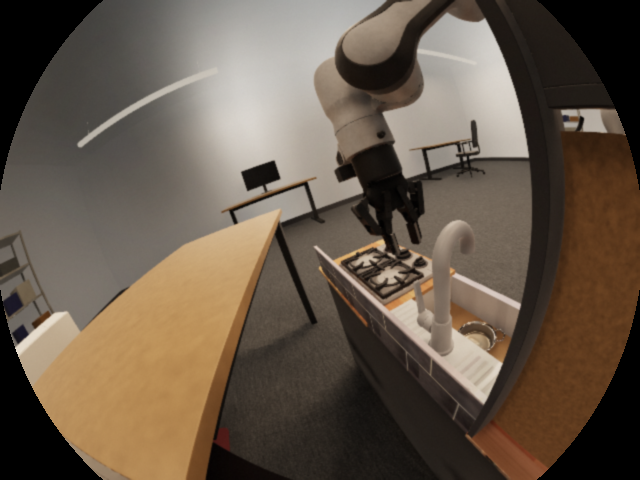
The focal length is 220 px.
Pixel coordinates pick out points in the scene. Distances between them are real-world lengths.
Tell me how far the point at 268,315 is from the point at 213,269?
1130mm

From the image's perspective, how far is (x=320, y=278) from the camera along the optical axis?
1.848 meters

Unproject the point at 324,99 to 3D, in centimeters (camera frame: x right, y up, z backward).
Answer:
(0.7, 22.3, -30.6)

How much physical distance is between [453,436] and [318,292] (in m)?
1.450

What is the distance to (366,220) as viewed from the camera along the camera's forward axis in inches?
12.94

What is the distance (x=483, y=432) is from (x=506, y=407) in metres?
0.058

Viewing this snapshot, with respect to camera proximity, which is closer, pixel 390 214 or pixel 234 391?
pixel 390 214

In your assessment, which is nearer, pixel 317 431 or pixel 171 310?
pixel 171 310

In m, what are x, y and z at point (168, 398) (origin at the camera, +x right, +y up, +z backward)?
(-0.157, -0.165, -0.152)

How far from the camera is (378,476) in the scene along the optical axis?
1.329 feet

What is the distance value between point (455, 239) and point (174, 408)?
1.259 ft

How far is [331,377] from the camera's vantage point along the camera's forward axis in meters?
0.894

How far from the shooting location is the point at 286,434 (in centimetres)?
64.7

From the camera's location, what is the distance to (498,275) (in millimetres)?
1078

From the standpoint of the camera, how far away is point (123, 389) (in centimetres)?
16.0

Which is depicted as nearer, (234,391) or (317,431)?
(317,431)

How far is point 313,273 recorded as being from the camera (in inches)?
77.73
